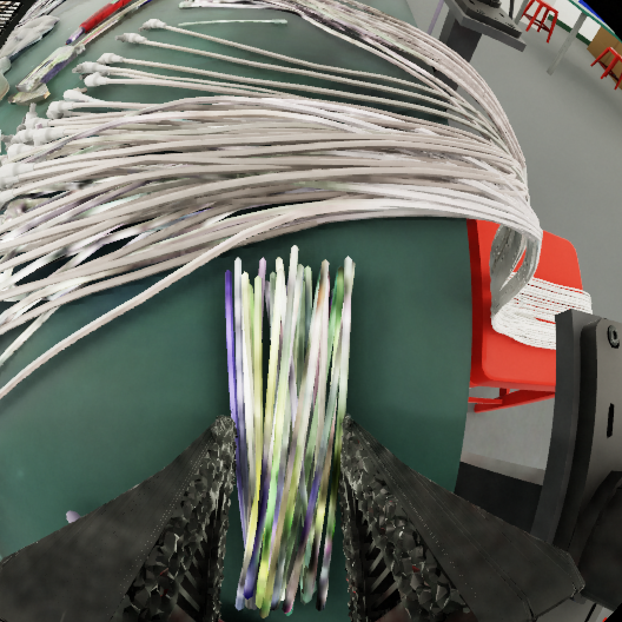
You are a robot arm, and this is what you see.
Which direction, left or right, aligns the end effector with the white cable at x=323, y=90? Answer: Right
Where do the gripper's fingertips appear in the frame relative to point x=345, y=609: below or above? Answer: Above
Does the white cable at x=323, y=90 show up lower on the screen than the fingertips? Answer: No
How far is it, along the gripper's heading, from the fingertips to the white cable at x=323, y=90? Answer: About 4.0 inches
